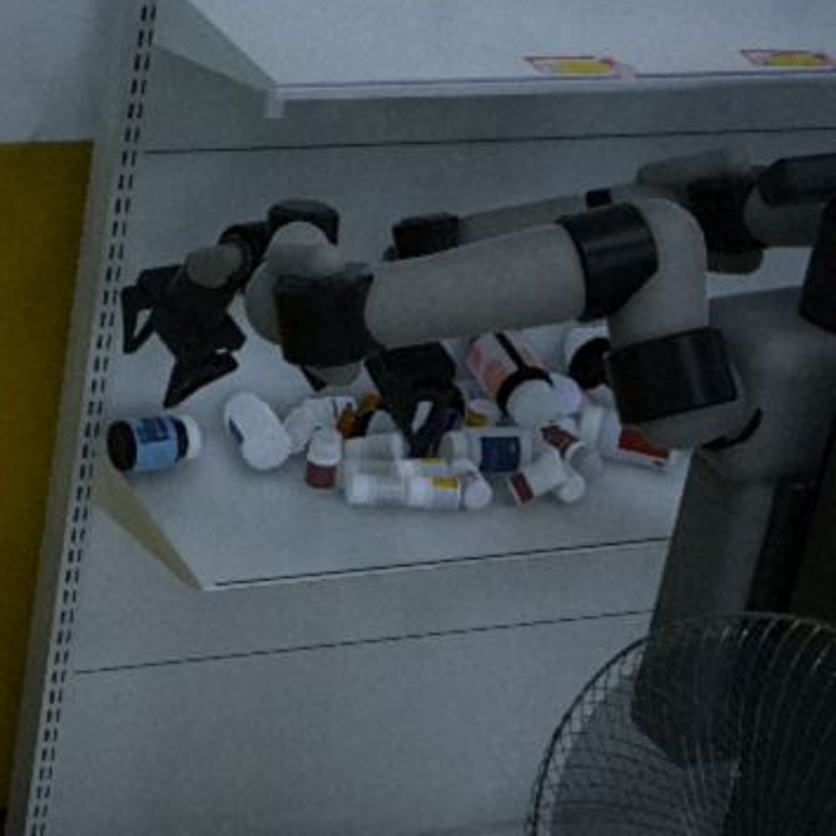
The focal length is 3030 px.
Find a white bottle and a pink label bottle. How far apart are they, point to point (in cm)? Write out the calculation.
White bottle: at (260, 445), depth: about 303.3 cm
Pink label bottle: at (532, 397), depth: about 308.9 cm
Offset in the image plane: about 28.2 cm
Depth offset = 308.9 - 303.3 = 5.6 cm
Straight-line distance = sqrt(offset in the image plane^2 + depth offset^2) = sqrt(28.2^2 + 5.6^2) = 28.8 cm
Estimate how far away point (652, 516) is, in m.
3.072
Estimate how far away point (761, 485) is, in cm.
246.3
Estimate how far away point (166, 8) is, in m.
2.823
